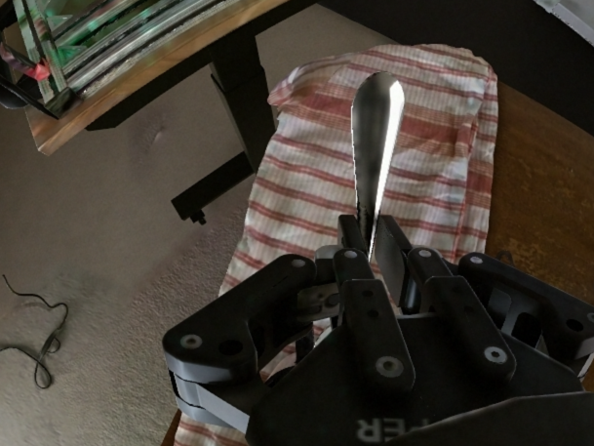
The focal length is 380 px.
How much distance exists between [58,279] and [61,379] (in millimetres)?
384

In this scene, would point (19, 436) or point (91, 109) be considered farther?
point (19, 436)

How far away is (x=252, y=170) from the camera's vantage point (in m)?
1.15

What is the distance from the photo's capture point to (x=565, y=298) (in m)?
0.10

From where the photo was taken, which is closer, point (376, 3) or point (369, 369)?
point (369, 369)

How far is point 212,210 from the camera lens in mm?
1238

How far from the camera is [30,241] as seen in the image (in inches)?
48.21

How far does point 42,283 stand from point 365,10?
166.7cm

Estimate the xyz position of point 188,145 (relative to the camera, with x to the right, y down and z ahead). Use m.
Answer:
(-0.382, -0.271, 1.274)

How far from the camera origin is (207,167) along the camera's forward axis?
1261 millimetres

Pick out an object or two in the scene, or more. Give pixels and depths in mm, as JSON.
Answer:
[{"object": "silver spoon", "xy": [376, 152], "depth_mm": 150}]

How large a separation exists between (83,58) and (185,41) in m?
0.13

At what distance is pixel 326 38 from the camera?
4.386 ft

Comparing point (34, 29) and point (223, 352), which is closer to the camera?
point (223, 352)

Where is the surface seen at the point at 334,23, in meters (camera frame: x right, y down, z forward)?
(0.153, -0.788, 1.348)

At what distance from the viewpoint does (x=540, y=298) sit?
3.91 inches

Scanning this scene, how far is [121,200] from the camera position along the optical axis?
49.05 inches

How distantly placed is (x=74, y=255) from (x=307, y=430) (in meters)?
1.42
